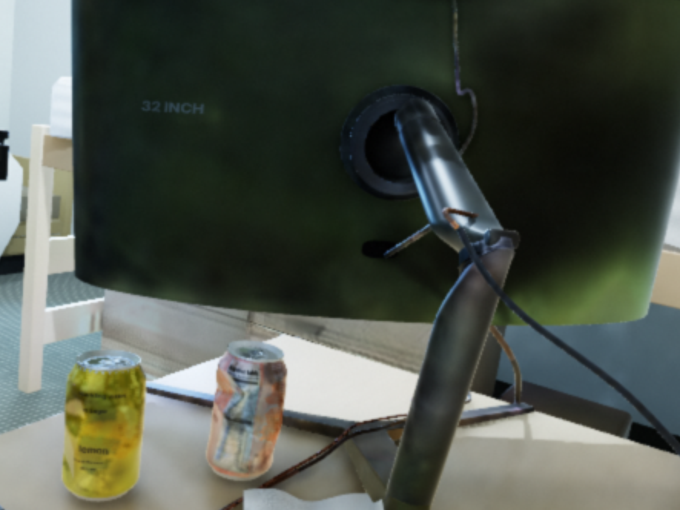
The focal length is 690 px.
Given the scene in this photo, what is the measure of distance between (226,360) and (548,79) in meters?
0.434

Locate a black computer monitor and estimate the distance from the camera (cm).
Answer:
(290,94), 69.9 cm

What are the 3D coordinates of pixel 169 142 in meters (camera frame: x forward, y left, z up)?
(0.721, 0.180, 0.119)

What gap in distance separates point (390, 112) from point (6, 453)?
497mm

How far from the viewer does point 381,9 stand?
69.6 cm

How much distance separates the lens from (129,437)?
22.41 inches

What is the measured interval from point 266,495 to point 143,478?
0.118 metres

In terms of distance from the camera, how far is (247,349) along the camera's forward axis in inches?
26.74

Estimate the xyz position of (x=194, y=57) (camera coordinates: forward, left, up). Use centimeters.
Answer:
(69.7, 14.9, 20.1)

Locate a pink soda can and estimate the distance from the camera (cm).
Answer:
[247, 455], 63.6 cm

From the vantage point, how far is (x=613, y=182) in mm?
778

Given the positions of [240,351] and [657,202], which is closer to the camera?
[240,351]

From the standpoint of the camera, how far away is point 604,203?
0.784 meters

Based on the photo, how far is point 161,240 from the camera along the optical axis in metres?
0.757

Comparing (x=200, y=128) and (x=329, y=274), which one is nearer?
(x=200, y=128)

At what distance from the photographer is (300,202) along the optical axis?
0.730 m

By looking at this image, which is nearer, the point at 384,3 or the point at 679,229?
the point at 384,3

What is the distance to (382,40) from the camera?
27.45 inches

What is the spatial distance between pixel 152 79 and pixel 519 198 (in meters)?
0.408

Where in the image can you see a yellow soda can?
(103, 446)
